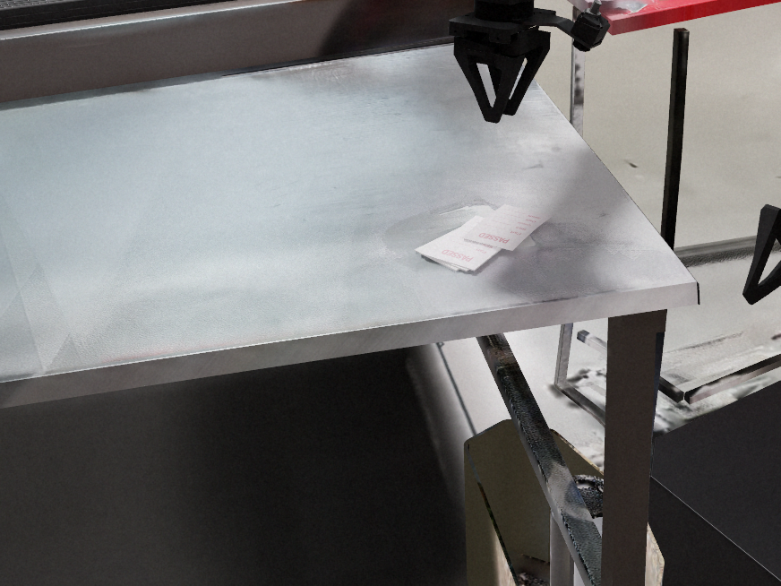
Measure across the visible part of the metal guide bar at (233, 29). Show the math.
Actual span ≈ 9.0 cm
Edge pixels: (229, 0), (239, 67)
Apparent span = sqrt((239 - 229)^2 + (67 - 0)^2) = 68 px
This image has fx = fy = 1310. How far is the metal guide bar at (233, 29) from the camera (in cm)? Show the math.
Distance from the camera = focal length * actual span / apparent span = 1310 * 9.0 / 68 = 173.4 cm
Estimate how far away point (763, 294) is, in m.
1.080
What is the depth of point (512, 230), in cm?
130.4
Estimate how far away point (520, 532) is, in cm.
203.0
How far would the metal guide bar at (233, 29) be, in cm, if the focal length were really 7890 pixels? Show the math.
Distance from the camera = focal length * actual span / apparent span = 7890 * 9.0 / 68 = 1044.3 cm
